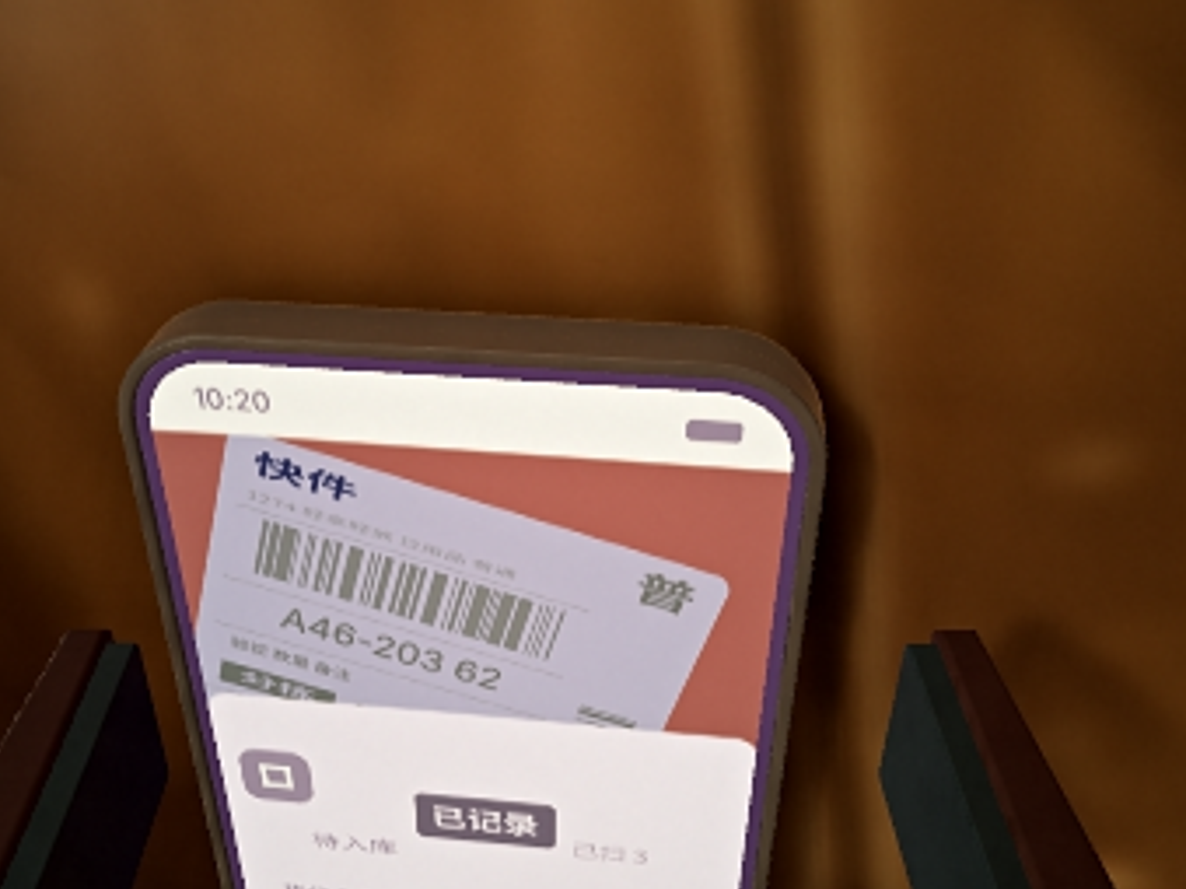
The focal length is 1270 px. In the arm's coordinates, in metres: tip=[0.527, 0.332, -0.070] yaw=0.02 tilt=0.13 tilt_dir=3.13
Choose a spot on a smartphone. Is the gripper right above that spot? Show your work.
Smartphone: pixel (334, 495)
Where the gripper would land: (531, 596)
Offset right in the image ≈ -0.023 m
Offset up in the image ≈ 0.012 m
Image right, in the arm's axes = (cos(yaw), sin(yaw)) = (cos(0.02), sin(0.02)) = (1.000, 0.020)
Image up, in the arm's axes = (-sin(yaw), cos(yaw)) = (-0.020, 1.000)
Move = offset right × image right + offset up × image up = -0.023 × (1.000, 0.020) + 0.012 × (-0.020, 1.000) = (-0.023, 0.012) m
Target = tip + move = (0.527, 0.332) + (-0.023, 0.012) = (0.504, 0.344) m
Distance to move = √((-0.023)² + 0.012²) = 0.026 m
Lined up (within 0.02 m)? 0.026 ≥ 0.02, so no
